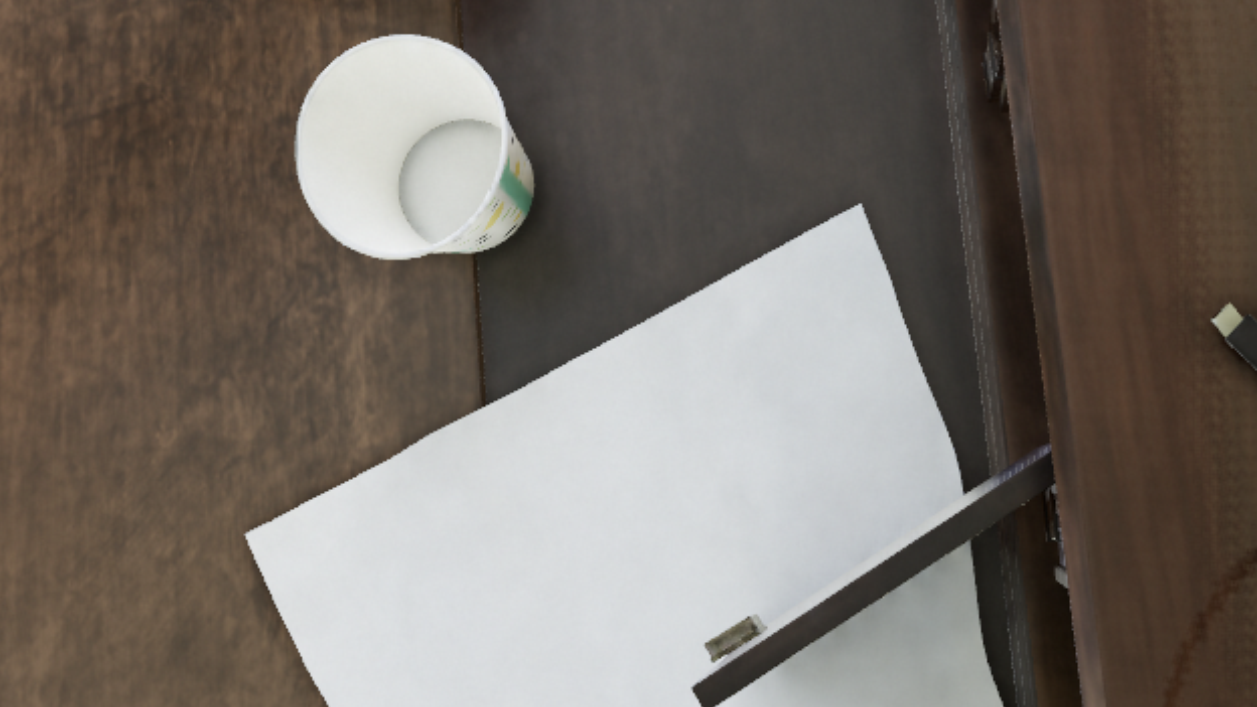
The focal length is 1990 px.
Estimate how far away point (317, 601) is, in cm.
86.8
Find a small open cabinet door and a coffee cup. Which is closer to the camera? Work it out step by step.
Small open cabinet door: pixel (957, 518), depth ≈ 64.8 cm
Coffee cup: pixel (452, 182), depth ≈ 89.8 cm
Depths: 64.8 < 89.8
Closer: small open cabinet door
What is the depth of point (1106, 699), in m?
0.612
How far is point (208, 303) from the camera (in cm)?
90.2
